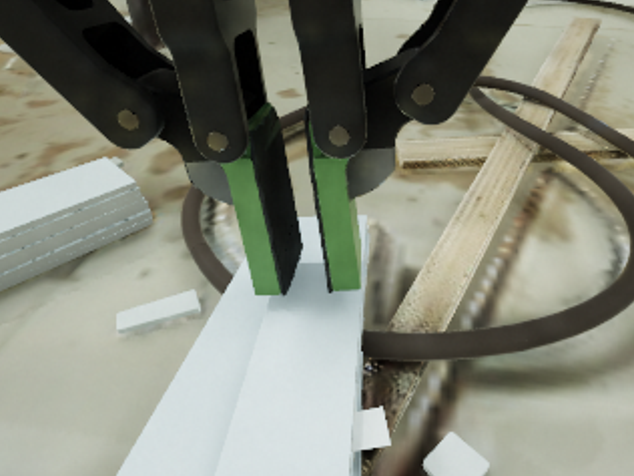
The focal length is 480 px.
The long wooden batten near 498,177 or the small white tile near 452,466, which one's closer?
Answer: The closer one is the small white tile.
quick q: the spot at pixel 251,217 farther from cam than the spot at pixel 185,57?
Answer: yes
Distance of the dark cord near 532,334 from the lens?
Answer: It's roughly 0.115 m from the lens.
Which of the spot at pixel 71,242 and the spot at pixel 107,25 is the camera farther from?
Answer: I think the spot at pixel 71,242.
